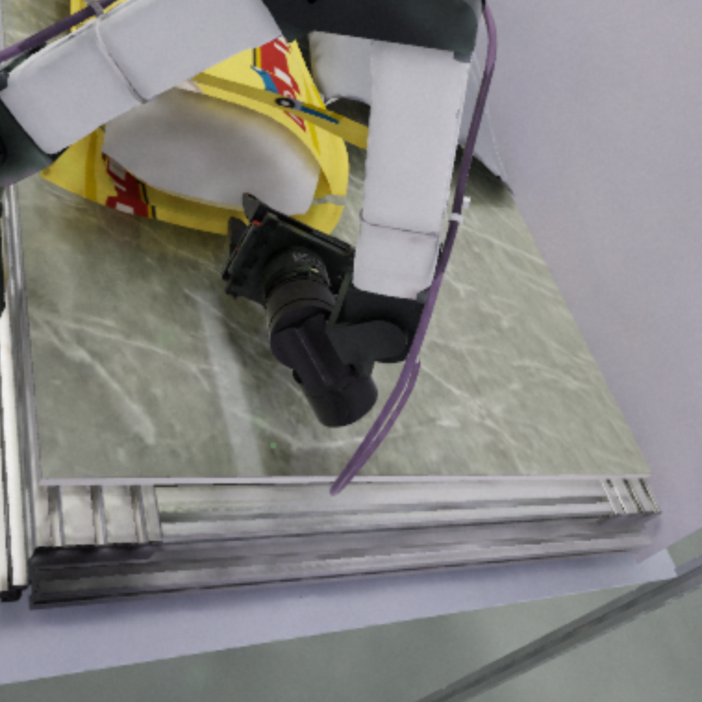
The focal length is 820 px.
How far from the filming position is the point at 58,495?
59.3 centimetres

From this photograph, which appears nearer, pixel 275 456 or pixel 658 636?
pixel 275 456

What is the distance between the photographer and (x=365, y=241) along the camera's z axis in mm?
545

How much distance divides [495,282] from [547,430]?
218 mm

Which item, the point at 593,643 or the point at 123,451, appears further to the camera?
the point at 593,643

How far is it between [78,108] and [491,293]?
2.002 feet

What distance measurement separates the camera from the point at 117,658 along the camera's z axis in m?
0.605

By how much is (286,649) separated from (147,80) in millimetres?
1168

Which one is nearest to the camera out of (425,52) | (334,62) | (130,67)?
(425,52)

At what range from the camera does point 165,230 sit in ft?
2.553

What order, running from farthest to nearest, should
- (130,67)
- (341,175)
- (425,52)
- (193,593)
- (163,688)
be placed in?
(163,688), (341,175), (193,593), (130,67), (425,52)

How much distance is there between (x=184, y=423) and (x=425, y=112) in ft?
1.061

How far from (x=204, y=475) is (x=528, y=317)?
1.747ft

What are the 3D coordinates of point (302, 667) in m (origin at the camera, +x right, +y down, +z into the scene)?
(-0.084, 0.553, 1.443)

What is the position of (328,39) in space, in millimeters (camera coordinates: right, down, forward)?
(-27, -377, 990)

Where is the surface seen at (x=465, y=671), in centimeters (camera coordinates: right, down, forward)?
(22.6, 63.0, 162.1)

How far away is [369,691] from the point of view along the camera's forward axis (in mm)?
1484

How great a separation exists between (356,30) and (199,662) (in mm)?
1168

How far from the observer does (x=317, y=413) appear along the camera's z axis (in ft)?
2.195

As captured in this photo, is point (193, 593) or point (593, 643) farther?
point (593, 643)

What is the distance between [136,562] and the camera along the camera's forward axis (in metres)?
0.619

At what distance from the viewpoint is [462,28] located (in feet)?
1.388

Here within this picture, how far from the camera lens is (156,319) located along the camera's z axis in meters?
0.709
